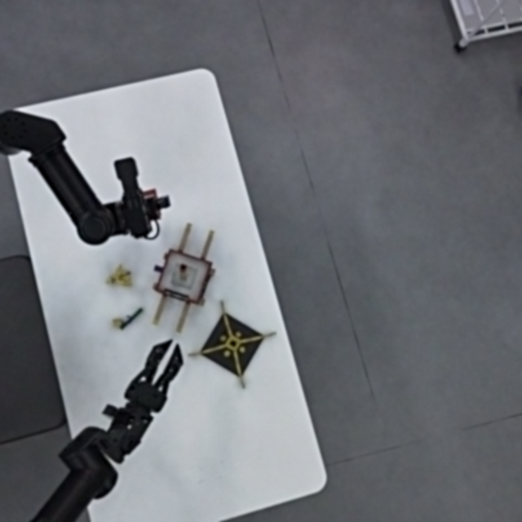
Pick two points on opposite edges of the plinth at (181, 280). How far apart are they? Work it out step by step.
Physical size ≈ 11.8 cm
Endpoints: (176, 299), (190, 255)
Size in the image = √((190 − 176)² + (299 − 255)²) = 46 px
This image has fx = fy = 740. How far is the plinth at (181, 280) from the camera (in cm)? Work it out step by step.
Depth = focal length × physical size / size in the image = 740 × 11.8 / 46 = 189.8 cm
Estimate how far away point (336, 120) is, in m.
2.98
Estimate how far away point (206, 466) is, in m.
1.90
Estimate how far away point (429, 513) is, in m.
2.70
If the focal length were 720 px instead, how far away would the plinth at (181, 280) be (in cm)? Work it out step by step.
Depth = focal length × physical size / size in the image = 720 × 11.8 / 46 = 184.7 cm
